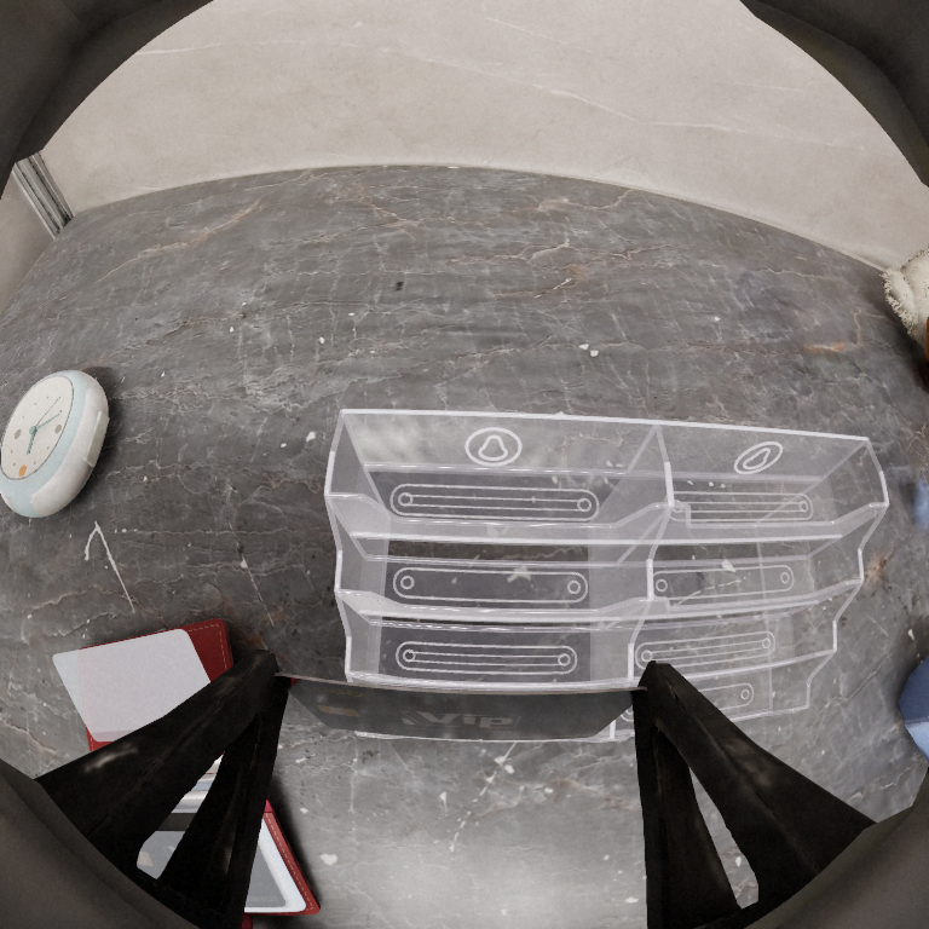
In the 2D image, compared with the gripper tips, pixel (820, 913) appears lower.
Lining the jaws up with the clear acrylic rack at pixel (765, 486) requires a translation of 4.6 inches to the right and 0.4 inches up.
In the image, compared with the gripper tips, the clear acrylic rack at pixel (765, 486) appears higher.
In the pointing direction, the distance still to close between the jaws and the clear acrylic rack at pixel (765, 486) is 3.2 inches.
